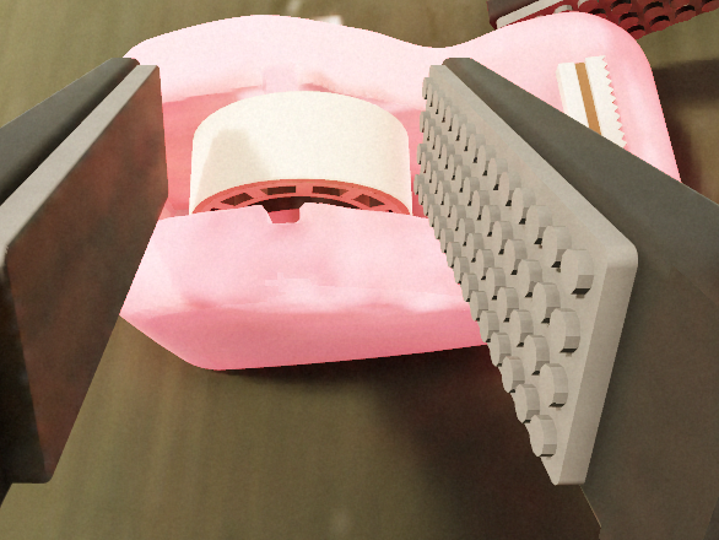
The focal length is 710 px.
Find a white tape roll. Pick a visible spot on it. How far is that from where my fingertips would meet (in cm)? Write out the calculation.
Where the fingertips would meet: at (290, 131), depth ≈ 10.6 cm
White tape roll: at (285, 150), depth ≈ 11.1 cm
Forward = object depth - fingertip depth = 11.1 - 10.6 = 0.5 cm
Right of the fingertips ≈ -0.1 cm
Down from the fingertips ≈ 0.2 cm
Distance = √(forward² + right² + down²) = √(0.5² + (-0.1)² + 0.2²) = 0.5 cm
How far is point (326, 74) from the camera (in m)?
0.12
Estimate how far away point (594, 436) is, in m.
0.05
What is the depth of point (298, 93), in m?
0.11
